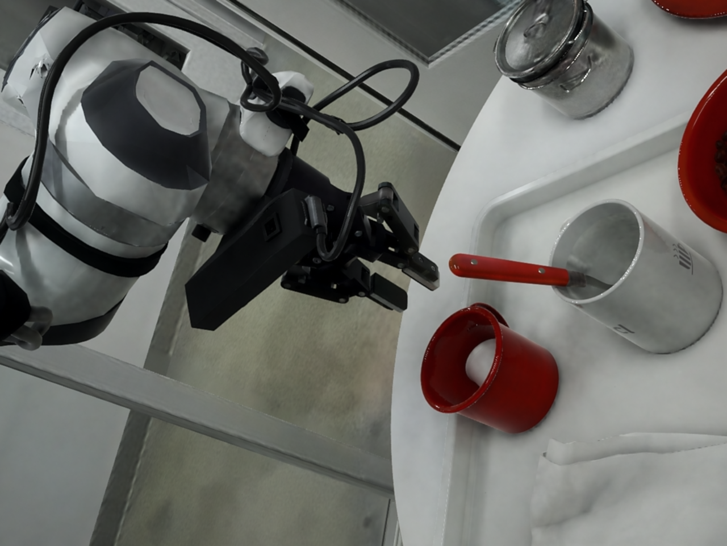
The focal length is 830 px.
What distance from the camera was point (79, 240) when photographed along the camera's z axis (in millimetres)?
478

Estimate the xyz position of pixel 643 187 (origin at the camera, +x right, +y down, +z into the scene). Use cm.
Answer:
(23.7, -7.2, 70.5)

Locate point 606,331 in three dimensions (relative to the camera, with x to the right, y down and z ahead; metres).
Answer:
(0.196, 0.047, 0.671)

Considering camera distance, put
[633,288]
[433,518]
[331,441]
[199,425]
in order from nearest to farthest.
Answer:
[633,288] < [433,518] < [199,425] < [331,441]

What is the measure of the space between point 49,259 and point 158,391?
1096mm

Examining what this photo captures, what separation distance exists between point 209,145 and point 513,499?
36.9 cm

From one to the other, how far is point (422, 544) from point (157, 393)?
2.944ft

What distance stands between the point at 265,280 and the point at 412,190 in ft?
6.357

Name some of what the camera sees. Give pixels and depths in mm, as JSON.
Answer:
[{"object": "red-handled spoon", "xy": [514, 271], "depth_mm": 586}, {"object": "red mug", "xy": [497, 404], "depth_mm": 658}, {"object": "white mug", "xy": [679, 307], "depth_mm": 577}, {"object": "metal pot", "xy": [518, 11], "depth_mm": 804}, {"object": "steel container", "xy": [613, 63], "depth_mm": 767}]

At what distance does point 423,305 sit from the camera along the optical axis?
897 mm

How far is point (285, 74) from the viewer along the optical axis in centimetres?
60.4

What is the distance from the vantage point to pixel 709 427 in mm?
565

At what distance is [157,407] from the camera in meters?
1.530

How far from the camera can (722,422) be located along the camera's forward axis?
0.560m

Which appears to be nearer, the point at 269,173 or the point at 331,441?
the point at 269,173

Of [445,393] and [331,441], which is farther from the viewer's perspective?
[331,441]

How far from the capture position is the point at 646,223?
22.08 inches

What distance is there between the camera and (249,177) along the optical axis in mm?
580
